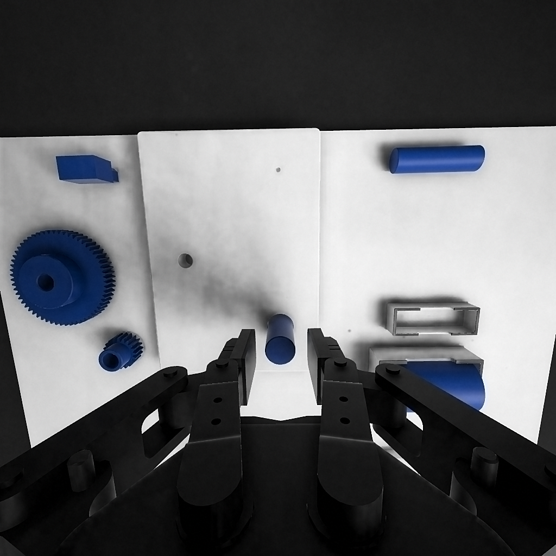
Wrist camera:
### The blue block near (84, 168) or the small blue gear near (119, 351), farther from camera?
the small blue gear

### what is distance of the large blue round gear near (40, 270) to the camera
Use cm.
17.0 cm

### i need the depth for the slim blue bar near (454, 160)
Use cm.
16.2 cm

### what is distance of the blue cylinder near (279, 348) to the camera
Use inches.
5.8 in

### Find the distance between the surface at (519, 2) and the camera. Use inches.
6.5 in

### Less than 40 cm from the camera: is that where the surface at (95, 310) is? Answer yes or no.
yes

